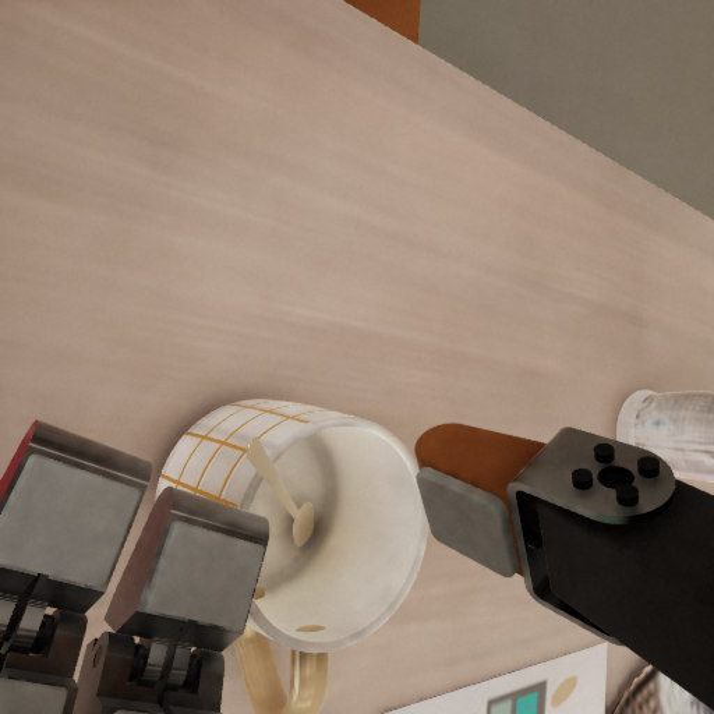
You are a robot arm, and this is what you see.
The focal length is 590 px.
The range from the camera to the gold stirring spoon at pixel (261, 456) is 16.8cm.
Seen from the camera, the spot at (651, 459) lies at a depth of 10.8cm.
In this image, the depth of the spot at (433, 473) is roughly 13.4cm.
